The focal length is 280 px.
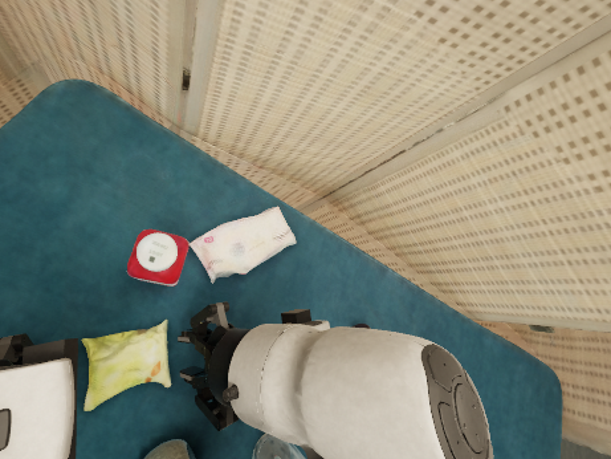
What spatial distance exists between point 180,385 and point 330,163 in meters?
0.575

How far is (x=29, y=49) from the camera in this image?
62.7 cm

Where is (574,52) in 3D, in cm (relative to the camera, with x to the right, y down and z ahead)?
(36.8, -24.6, 40.3)

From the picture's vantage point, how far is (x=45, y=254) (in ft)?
1.252

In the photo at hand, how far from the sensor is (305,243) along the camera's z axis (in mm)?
574

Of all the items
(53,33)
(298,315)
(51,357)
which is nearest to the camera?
(51,357)

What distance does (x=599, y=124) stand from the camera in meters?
0.422

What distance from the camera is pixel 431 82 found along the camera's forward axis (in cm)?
45.0

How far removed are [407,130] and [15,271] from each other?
27.80 inches

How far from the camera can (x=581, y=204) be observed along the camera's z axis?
49.1 centimetres

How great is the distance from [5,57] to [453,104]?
101.0 cm

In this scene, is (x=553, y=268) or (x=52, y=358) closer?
(x=52, y=358)

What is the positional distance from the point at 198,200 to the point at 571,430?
44.46 inches

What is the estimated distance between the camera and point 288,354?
0.722 feet

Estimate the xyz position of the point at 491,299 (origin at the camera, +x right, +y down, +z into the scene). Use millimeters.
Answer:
(444, 166, 721)

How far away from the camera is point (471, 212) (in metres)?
0.635

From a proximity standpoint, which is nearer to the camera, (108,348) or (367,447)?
(367,447)
